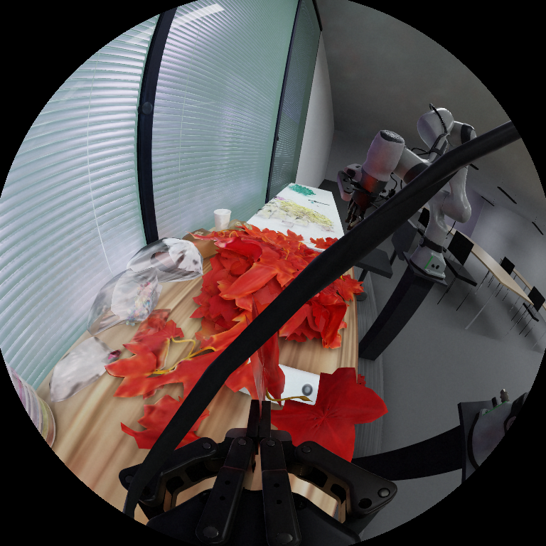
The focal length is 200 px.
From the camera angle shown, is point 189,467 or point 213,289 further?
point 213,289

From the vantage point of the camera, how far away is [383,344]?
106.7 centimetres

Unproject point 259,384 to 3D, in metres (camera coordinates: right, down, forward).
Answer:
(-0.010, 0.082, 0.127)

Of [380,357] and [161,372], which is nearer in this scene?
[161,372]

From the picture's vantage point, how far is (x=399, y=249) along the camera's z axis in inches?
50.00

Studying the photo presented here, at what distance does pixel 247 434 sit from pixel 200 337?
0.31 m

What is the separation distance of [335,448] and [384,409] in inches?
2.71

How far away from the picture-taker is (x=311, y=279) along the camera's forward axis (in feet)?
0.10

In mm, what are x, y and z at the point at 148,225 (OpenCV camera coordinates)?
(-357, -135, 468)

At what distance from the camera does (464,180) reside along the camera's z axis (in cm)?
46.2

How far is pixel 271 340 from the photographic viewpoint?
195 mm

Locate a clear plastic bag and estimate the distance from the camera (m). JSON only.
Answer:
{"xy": [183, 257], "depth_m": 0.425}

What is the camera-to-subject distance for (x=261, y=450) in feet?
0.23

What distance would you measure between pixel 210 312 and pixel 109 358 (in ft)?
0.80

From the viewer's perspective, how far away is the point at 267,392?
0.492ft

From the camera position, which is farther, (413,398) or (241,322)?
(413,398)

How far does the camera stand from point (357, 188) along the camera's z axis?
1.595 feet

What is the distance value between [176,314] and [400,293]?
104.6 centimetres
